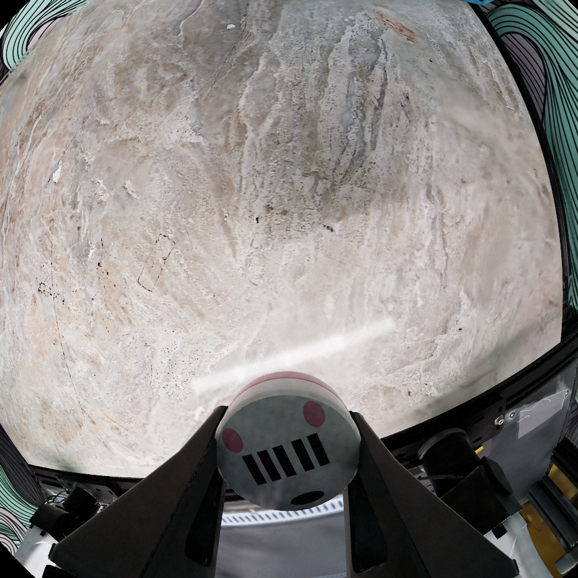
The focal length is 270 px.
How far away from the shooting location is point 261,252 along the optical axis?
0.23 metres

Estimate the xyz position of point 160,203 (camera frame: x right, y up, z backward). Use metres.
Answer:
(-0.117, 0.077, -0.218)

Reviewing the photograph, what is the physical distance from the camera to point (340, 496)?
288 mm

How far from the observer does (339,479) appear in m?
0.07

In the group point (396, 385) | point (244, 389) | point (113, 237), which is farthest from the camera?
point (396, 385)

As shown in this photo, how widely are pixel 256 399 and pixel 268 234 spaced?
0.17 m

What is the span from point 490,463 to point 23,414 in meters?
0.71

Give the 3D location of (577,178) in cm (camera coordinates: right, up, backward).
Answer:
(39.9, 15.4, -19.6)

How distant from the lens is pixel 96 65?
0.595 feet

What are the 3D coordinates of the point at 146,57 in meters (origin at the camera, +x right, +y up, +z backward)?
(-0.153, 0.243, -0.183)

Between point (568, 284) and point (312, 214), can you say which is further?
point (568, 284)

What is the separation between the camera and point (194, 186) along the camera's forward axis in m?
0.21

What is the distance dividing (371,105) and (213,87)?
5.71 inches

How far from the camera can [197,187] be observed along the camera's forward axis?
0.704ft

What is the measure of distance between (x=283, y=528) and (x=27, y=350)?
0.48 meters

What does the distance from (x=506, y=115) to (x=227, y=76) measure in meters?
0.30

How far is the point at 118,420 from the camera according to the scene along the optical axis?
0.27 metres

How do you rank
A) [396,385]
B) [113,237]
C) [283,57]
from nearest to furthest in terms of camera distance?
[283,57] < [113,237] < [396,385]

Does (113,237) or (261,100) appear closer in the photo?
(261,100)

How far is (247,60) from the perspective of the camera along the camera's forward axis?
0.614ft

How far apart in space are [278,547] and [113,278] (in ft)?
1.66

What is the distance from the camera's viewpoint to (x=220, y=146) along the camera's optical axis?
0.678ft

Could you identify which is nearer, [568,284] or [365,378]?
[365,378]
